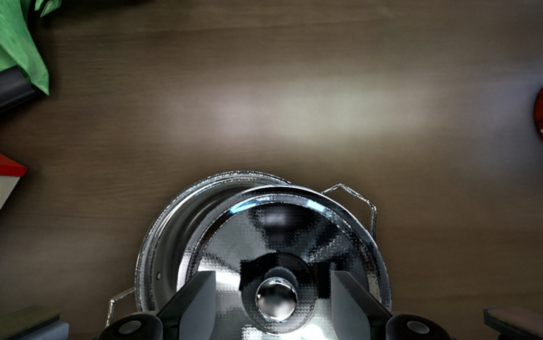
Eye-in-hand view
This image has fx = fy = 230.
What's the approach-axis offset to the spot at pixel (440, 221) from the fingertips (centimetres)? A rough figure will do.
4 cm
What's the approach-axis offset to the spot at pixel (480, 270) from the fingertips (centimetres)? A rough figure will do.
4 cm
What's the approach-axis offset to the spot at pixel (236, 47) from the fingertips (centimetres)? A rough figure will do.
5 cm
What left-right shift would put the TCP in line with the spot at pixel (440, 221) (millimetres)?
101 mm to the right
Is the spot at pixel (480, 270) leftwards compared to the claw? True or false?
False
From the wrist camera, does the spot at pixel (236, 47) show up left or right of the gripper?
Left
